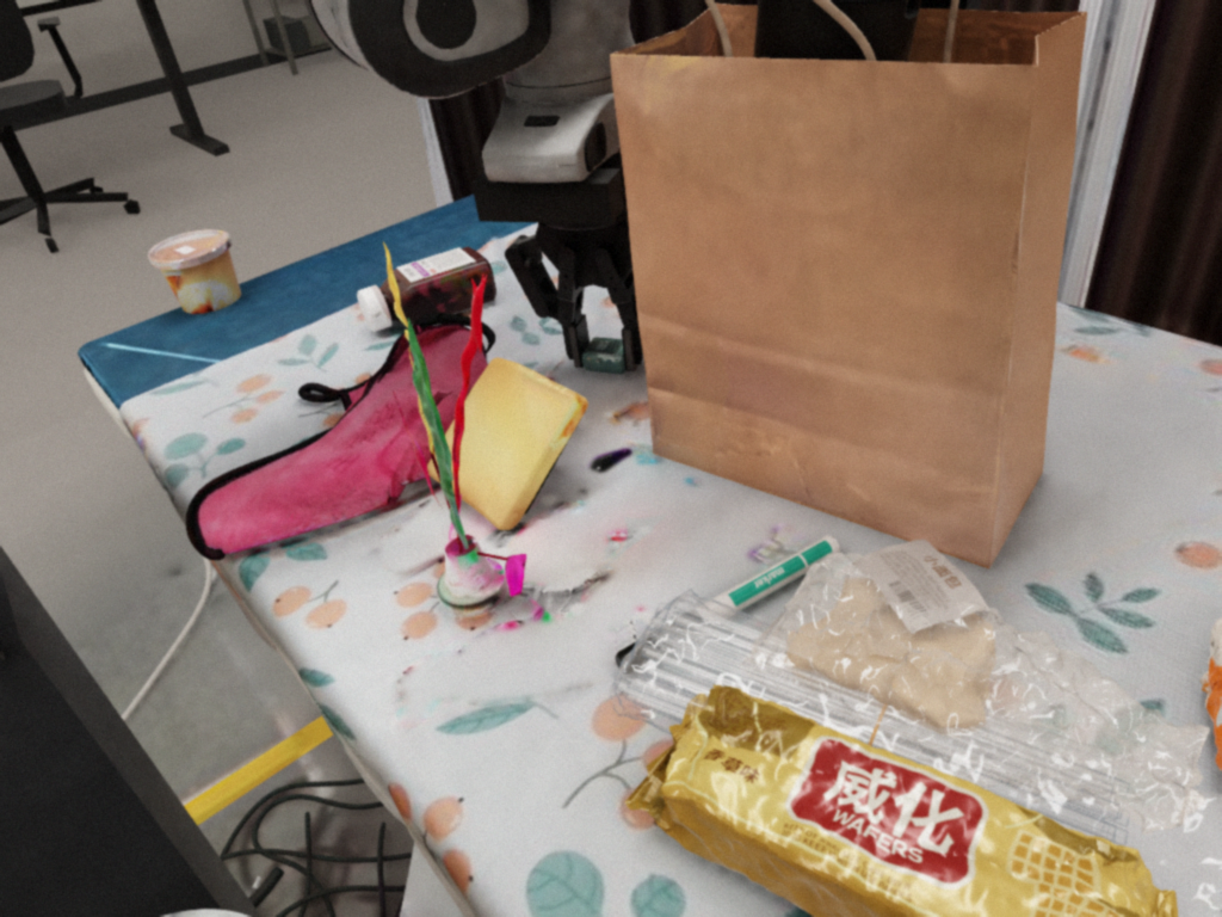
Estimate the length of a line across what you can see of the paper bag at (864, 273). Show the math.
Actual span ≈ 22.8 cm
Opposite edges: (631, 252), (1057, 292)
Apparent span = √((1057 - 631)² + (292 - 252)²) = 428 px
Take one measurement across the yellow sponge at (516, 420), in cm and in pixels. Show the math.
Actual span ≈ 9.4 cm
Opposite edges: (469, 503), (542, 375)
Apparent span = √((542 - 469)² + (503 - 375)²) = 147 px
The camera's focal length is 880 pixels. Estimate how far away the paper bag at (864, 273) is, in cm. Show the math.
Distance from the camera = focal length · actual span / apparent span = 880 · 22.8 / 428 = 46.9 cm
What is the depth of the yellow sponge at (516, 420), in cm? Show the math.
Distance from the camera = focal length · actual span / apparent span = 880 · 9.4 / 147 = 56.3 cm
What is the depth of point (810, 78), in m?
0.389
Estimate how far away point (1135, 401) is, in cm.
58.5
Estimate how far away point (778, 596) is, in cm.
48.0
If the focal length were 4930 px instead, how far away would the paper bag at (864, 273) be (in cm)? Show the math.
Distance from the camera = focal length · actual span / apparent span = 4930 · 22.8 / 428 = 262.6 cm
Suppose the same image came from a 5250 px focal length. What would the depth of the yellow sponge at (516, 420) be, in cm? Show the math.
Distance from the camera = focal length · actual span / apparent span = 5250 · 9.4 / 147 = 335.7 cm
